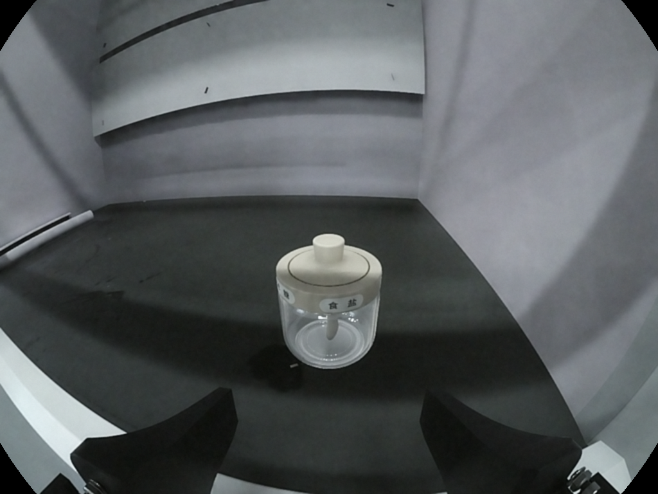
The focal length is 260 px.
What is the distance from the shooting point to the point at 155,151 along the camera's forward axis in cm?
75.1

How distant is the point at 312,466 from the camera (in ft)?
0.404

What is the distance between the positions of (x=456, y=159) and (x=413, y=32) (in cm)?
40.5

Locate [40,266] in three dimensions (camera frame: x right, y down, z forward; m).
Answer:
(-0.647, 0.044, 0.334)

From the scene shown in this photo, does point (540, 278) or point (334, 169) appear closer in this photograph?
point (540, 278)

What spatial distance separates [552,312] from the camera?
6.92 inches

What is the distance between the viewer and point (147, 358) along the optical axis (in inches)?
7.55

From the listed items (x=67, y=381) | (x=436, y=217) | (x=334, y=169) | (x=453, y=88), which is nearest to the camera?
(x=67, y=381)

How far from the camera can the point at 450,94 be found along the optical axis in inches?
16.72

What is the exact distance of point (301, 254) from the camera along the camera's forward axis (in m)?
0.212

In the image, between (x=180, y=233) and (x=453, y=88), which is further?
(x=180, y=233)

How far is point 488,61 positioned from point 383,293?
0.356 m

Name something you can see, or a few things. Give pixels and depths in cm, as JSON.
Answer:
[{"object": "jar", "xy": [311, 312], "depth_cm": 17.1}]

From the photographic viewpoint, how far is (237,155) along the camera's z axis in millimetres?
741

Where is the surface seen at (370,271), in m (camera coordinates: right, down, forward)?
(0.030, 0.017, 0.187)

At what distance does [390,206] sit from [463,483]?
63.6cm

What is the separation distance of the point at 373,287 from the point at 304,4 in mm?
760

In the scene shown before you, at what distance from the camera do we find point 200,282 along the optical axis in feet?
1.053
